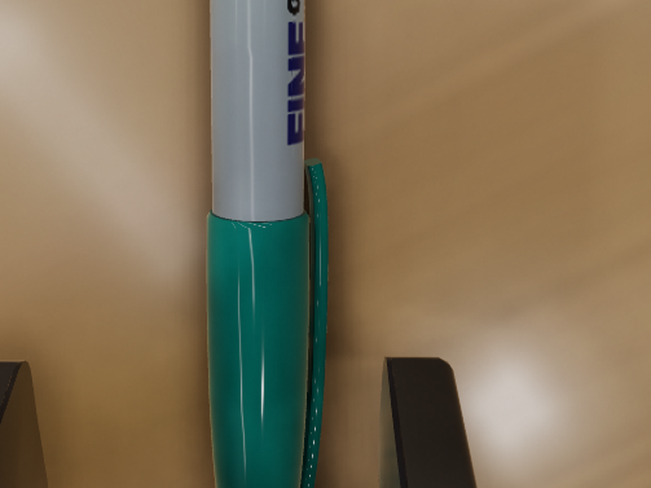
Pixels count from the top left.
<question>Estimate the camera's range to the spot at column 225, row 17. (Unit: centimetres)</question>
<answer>11.6 cm</answer>
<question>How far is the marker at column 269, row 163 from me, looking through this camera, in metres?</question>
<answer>0.119 m</answer>
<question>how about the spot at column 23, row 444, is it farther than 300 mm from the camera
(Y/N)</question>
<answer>N</answer>
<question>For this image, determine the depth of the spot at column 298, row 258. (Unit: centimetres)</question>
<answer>12.4 cm</answer>
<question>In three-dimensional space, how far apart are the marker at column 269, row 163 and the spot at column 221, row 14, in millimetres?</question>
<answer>17 mm</answer>
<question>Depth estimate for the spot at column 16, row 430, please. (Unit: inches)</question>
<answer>4.1 in</answer>
